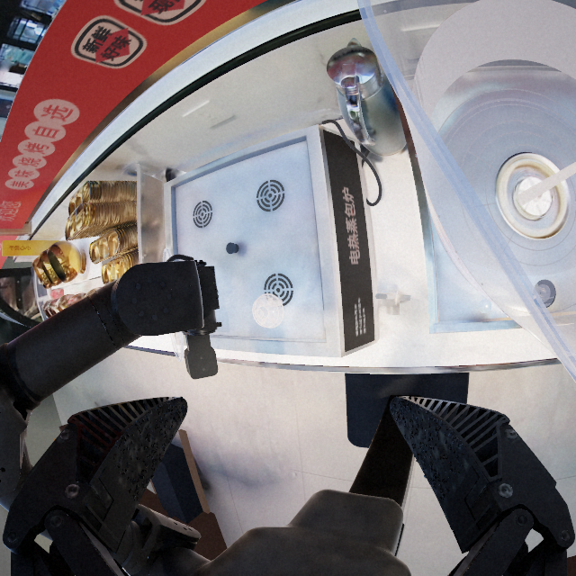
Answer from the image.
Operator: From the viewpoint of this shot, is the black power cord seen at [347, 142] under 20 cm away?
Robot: No
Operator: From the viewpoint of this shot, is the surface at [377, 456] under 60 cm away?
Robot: No
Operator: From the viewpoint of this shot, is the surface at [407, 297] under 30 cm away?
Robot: No
